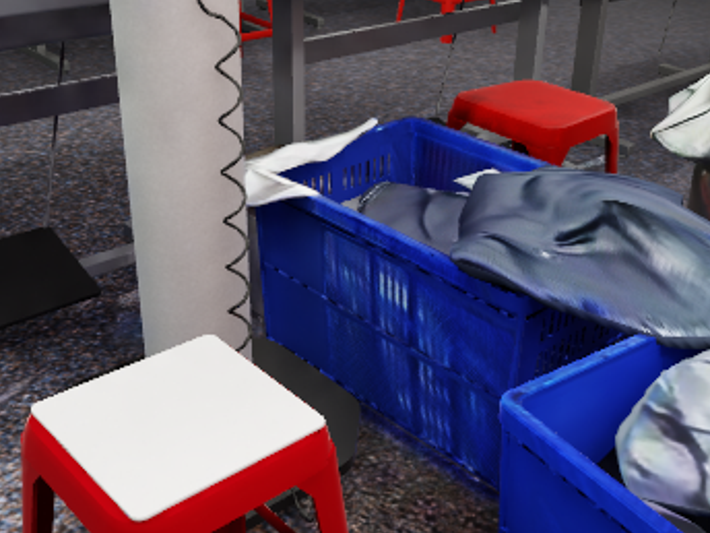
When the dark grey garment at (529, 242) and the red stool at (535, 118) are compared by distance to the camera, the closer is the dark grey garment.
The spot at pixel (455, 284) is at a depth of 5 feet.
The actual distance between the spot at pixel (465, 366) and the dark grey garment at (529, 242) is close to 1 foot.
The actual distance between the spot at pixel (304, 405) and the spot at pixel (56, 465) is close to 1 foot.
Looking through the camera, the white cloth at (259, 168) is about 6 feet away.
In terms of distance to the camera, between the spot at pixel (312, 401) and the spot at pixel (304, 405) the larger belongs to the spot at pixel (312, 401).
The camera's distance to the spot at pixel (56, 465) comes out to 3 feet.
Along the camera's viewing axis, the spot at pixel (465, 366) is 5 feet out.
